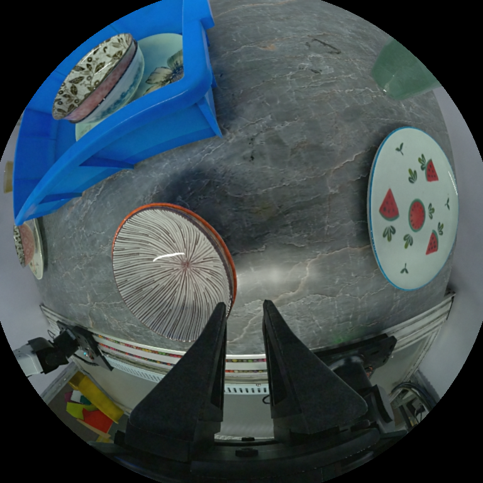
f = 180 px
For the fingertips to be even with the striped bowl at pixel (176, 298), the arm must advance 47 mm.
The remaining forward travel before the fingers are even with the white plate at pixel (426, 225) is 59 mm.
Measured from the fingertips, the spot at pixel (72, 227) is 316 mm away.
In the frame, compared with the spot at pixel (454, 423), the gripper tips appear higher.
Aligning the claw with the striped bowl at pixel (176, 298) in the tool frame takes 66 mm to the left and 48 mm down.
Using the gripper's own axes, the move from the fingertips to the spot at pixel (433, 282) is 317 mm to the right, 52 mm down and 28 mm forward.
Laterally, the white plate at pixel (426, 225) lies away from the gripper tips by 245 mm to the right.
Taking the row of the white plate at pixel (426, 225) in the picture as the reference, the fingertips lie below it.
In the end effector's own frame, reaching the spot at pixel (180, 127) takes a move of 48 mm to the left, 106 mm up and 84 mm forward.
